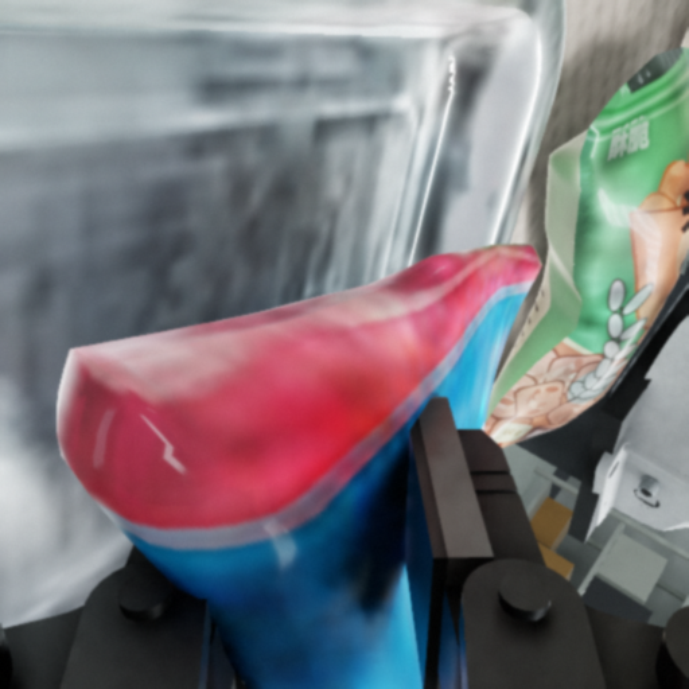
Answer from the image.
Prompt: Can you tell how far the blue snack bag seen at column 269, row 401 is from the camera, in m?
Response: about 0.073 m

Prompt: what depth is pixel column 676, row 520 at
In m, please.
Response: about 0.609 m

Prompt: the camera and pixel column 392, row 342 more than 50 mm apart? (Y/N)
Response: Y

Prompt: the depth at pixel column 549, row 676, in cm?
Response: about 6.4 cm

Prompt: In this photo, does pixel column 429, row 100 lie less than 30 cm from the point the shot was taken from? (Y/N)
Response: Y

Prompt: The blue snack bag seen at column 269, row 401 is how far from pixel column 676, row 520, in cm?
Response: about 62.5 cm

